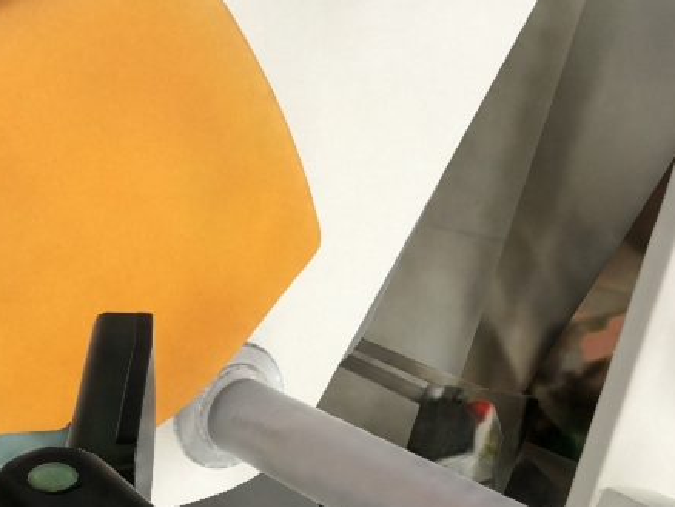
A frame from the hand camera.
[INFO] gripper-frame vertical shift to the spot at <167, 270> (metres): down by 0.043
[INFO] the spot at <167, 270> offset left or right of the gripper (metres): left by 0.037
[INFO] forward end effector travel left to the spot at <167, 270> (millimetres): 129
